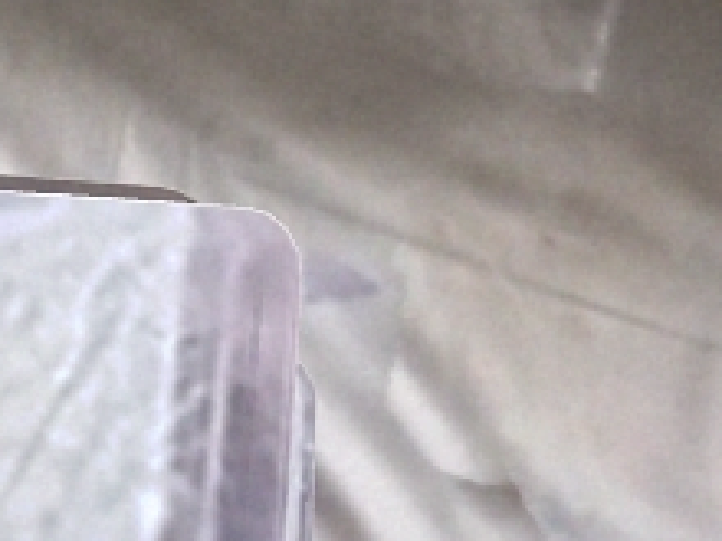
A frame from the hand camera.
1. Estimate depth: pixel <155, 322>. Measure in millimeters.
192 millimeters or so.
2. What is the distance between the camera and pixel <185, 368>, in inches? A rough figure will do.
7 inches.
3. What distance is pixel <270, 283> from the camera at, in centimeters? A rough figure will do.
Looks like 19 centimeters.
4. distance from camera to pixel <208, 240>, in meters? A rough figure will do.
Its depth is about 0.20 meters.
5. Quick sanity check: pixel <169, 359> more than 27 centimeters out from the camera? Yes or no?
No.
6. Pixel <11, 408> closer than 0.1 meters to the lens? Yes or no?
No.
